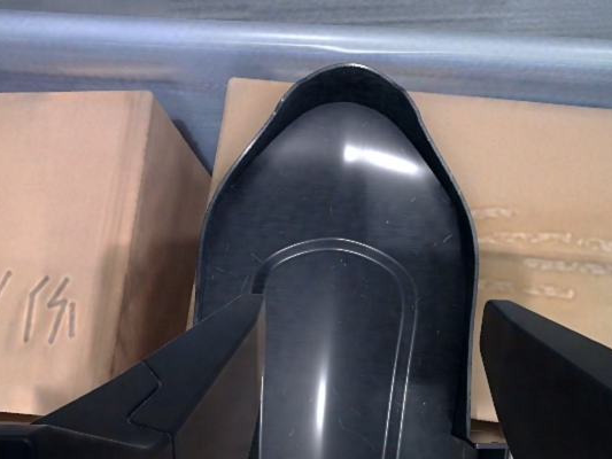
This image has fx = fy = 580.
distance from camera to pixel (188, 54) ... 34.0 centimetres
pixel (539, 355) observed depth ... 8.3 centimetres
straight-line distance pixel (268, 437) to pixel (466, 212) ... 13.7 centimetres
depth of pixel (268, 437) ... 26.9 centimetres
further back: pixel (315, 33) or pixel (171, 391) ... pixel (315, 33)
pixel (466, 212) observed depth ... 25.9 centimetres
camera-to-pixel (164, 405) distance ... 6.2 centimetres
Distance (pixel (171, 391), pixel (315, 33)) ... 30.0 centimetres
